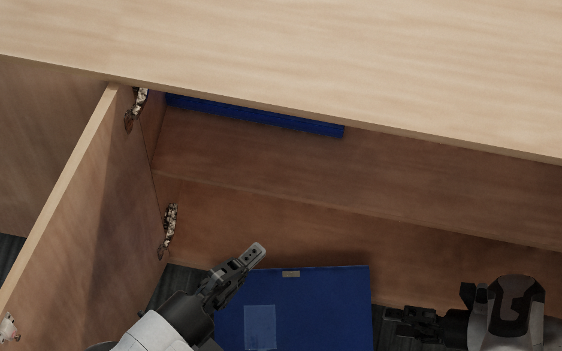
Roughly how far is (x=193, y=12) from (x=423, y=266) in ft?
3.12

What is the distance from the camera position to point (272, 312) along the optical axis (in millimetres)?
2306

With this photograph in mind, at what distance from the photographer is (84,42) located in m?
1.61

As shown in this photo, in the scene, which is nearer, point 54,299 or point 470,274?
point 54,299

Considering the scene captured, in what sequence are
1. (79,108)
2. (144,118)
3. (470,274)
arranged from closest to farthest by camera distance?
(79,108)
(144,118)
(470,274)

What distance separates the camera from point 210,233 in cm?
239.5

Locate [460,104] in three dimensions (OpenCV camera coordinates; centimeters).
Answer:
(24.9, -9.9, 158.3)

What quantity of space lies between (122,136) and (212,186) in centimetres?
73.0

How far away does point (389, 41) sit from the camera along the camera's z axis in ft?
5.32

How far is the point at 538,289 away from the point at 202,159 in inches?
24.45

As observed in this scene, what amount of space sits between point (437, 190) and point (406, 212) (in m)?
0.07

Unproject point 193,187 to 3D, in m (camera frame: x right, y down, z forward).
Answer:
(-0.186, 0.026, 2.435)

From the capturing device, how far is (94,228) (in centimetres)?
175.6

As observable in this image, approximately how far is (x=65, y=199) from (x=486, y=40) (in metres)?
0.63

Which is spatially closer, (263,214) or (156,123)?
(156,123)

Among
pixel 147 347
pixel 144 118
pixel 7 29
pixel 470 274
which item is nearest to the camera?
pixel 147 347

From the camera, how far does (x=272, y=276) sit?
7.616ft

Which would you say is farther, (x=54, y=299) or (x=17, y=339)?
(x=54, y=299)

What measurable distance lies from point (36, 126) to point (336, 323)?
2.571 feet

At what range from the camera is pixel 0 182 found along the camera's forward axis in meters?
2.11

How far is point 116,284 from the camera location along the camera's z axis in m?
2.02

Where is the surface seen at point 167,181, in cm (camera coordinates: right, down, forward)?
(-22.1, 1.1, 221.8)

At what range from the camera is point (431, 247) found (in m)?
2.39
